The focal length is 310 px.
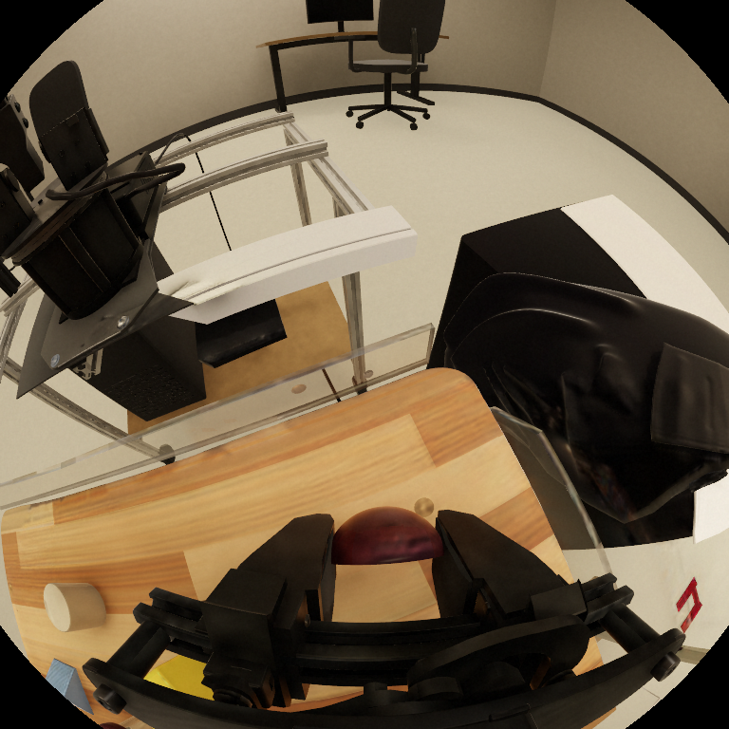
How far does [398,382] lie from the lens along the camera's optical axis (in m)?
0.159

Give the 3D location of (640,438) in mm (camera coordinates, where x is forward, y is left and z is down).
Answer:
(161, -206, 55)

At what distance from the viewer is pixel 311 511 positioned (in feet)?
0.420

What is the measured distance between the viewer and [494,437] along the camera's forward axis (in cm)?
14.2

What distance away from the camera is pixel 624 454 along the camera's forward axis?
6.87 inches

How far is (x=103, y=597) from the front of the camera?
95 mm

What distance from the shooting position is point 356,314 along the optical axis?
0.470 meters

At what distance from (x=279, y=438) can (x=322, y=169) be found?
297 mm

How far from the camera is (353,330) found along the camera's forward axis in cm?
49.2

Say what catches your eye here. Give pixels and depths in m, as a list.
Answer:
- dark red egg (375, 536): 0.059 m

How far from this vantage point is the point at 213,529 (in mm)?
122

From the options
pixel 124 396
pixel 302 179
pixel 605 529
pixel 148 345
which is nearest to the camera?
pixel 605 529

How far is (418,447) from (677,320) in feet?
1.059

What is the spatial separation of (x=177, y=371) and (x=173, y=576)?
16.61 inches

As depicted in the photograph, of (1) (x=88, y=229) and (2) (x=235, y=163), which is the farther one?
(2) (x=235, y=163)

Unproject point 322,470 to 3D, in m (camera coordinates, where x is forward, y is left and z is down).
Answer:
(0.137, 0.020, 0.049)

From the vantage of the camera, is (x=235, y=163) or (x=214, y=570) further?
(x=235, y=163)

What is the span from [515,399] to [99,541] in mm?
356
